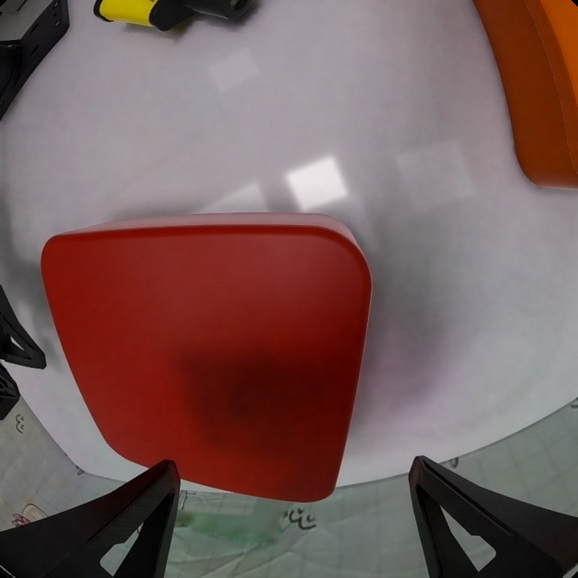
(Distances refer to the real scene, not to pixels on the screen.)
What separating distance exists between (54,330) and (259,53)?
1.035 ft

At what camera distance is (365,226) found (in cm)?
15.1

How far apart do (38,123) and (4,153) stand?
82 mm

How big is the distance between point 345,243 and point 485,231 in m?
0.113

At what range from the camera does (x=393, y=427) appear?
197mm

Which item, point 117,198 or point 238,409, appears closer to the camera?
point 238,409

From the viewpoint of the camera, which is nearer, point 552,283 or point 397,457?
point 552,283

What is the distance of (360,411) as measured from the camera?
0.640 feet

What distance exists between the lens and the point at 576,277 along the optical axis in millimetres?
133

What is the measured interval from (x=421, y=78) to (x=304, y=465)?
0.232 m

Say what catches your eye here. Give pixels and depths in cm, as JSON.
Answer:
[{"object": "red case lid", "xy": [266, 353], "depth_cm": 11.1}]

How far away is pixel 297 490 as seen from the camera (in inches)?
5.75

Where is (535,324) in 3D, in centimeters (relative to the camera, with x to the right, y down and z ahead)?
(18.7, 2.7, 15.2)

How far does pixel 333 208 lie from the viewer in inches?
5.90

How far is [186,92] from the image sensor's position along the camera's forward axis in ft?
0.444

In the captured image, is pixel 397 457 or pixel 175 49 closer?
pixel 175 49

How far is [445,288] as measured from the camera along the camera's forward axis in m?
0.155

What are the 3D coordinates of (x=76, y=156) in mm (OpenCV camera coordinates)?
(-168, -104, 157)
